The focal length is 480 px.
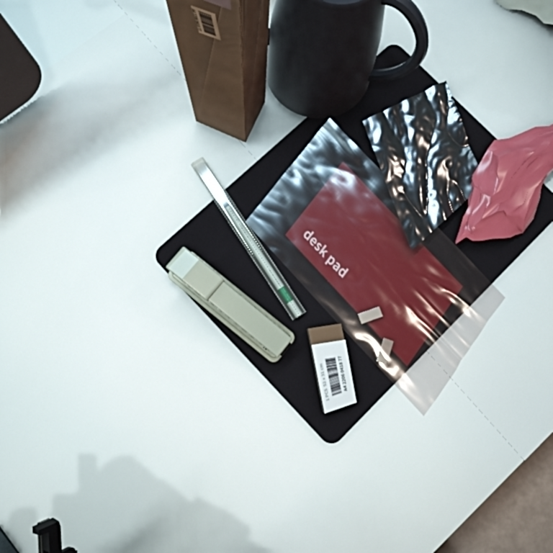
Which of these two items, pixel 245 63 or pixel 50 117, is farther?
pixel 50 117

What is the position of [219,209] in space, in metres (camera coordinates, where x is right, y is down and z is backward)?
(-0.065, -0.077, -0.550)

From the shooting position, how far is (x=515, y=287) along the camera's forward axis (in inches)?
21.86

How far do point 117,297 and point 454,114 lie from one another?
0.447m

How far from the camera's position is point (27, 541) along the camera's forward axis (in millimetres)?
488

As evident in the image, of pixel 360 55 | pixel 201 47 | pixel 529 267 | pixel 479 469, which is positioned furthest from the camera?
pixel 529 267

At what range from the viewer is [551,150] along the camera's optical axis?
55.4 centimetres

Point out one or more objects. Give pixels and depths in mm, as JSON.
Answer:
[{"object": "brown cardboard box", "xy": [222, 60], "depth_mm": 418}, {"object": "beige stapler", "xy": [200, 286], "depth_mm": 474}, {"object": "pink packet", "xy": [508, 159], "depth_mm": 542}, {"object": "shiny dark bag", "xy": [430, 151], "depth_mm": 558}]

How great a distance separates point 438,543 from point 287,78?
0.525 m

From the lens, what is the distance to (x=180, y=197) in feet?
1.813

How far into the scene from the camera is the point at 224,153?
564 millimetres

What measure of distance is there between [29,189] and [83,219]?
0.235 ft

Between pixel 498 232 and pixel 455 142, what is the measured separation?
117 millimetres

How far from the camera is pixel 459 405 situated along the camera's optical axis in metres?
0.531

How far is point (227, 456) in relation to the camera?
1.675ft

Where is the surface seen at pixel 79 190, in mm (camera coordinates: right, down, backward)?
(-226, -99, -548)

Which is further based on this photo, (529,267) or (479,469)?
(529,267)

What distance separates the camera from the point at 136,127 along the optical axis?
564 mm
